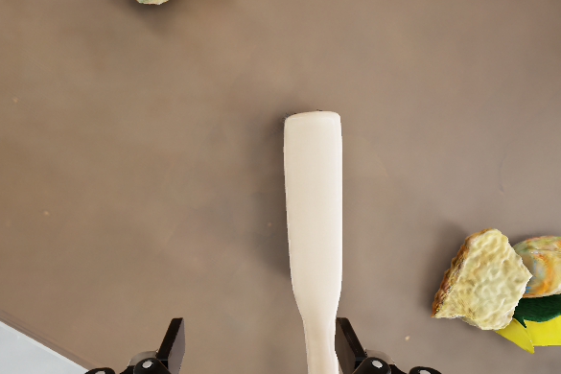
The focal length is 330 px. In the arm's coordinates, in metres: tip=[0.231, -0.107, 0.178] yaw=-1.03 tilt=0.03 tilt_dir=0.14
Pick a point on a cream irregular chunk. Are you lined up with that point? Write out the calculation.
Cream irregular chunk: at (484, 264)
Where the gripper would land: (257, 265)
Gap right in the picture ≈ 0.179 m
Gap up in the picture ≈ 0.013 m
Picture right, in the arm's axes = (cos(yaw), sin(yaw)) = (cos(-1.03), sin(-1.03)) = (0.515, -0.857)
Picture up, in the arm's axes = (-sin(yaw), cos(yaw)) = (0.857, 0.515)
Move = gap right * picture right + gap up * picture up = 0.179 * (0.515, -0.857) + 0.013 * (0.857, 0.515) = (0.103, -0.147) m
Goal = tip + move = (0.231, -0.107) + (0.103, -0.147) = (0.334, -0.254) m
Length of the move = sqrt(0.103^2 + (-0.147)^2) = 0.179 m
Lined up (within 0.02 m)? 0.179 >= 0.02, so no
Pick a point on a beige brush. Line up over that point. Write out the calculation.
Beige brush: at (310, 142)
Where the gripper would land: (257, 265)
Gap right in the picture ≈ 0.033 m
Gap up in the picture ≈ 0.106 m
Picture right, in the arm's axes = (cos(yaw), sin(yaw)) = (cos(-1.03), sin(-1.03)) = (0.515, -0.857)
Picture up, in the arm's axes = (-sin(yaw), cos(yaw)) = (0.857, 0.515)
Move = gap right * picture right + gap up * picture up = 0.033 * (0.515, -0.857) + 0.106 * (0.857, 0.515) = (0.108, 0.026) m
Goal = tip + move = (0.231, -0.107) + (0.108, 0.026) = (0.339, -0.081) m
Length of the move = sqrt(0.108^2 + 0.026^2) = 0.111 m
Already lined up (within 0.02 m)? 0.111 >= 0.02, so no
